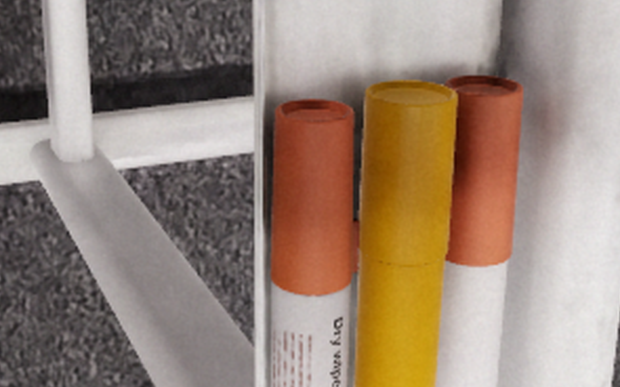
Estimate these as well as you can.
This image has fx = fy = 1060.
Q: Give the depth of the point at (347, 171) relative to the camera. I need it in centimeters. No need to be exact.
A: 23 cm
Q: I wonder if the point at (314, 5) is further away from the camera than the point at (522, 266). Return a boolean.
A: false
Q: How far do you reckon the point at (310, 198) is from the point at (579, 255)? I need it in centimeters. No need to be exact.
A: 7 cm
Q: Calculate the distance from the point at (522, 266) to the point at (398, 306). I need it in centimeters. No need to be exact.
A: 4 cm
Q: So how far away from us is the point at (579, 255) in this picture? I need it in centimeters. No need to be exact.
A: 26 cm
